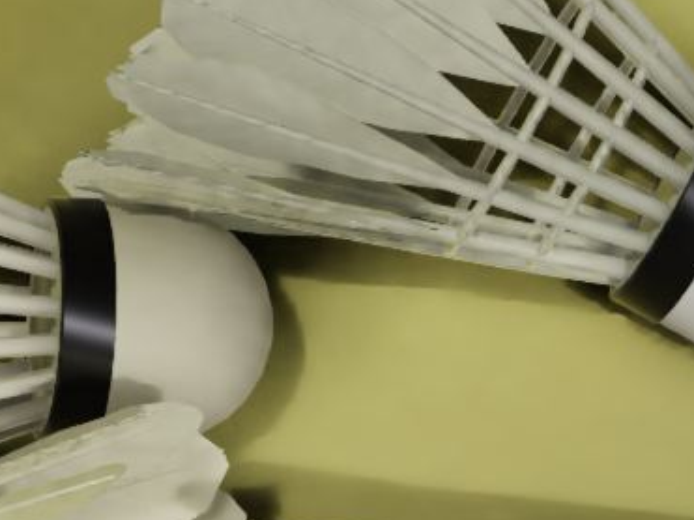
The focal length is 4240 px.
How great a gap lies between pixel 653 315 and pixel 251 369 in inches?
1.74

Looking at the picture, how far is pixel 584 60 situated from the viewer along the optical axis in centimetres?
44.9

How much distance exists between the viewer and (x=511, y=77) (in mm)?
446

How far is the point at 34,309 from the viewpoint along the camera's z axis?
1.473ft

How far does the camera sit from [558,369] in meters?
0.476

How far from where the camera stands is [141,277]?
452 millimetres

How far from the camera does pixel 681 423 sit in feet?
1.552

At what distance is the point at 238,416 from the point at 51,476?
0.037m

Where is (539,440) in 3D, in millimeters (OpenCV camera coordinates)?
(21, 20, 473)

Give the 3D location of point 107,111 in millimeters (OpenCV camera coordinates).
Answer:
(-27, -17, 487)

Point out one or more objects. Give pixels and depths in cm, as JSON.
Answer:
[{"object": "white shuttlecock", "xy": [173, 283], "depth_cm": 45.2}]

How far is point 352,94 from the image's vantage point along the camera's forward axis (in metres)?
0.442

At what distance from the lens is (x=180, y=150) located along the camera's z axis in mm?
482

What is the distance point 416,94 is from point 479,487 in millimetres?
52

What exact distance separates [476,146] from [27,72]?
0.172 feet
